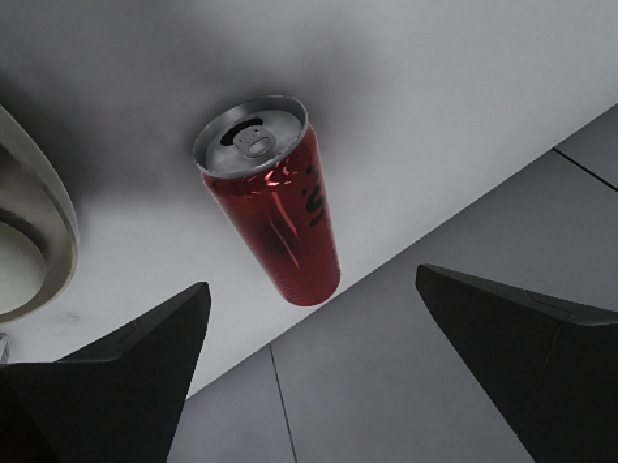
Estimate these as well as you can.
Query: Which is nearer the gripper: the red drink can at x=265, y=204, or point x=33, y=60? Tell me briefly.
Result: The red drink can at x=265, y=204 is the nearer one.
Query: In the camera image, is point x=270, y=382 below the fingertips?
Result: Yes.
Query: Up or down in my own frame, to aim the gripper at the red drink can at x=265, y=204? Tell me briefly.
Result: You'd move up.
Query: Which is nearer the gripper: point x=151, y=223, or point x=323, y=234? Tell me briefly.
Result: Point x=323, y=234 is the nearer one.
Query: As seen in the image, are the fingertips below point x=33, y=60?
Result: Yes.
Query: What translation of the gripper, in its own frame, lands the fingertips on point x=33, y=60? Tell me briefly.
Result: Go 4.3 inches left, 3.3 inches up and 1.1 inches forward.
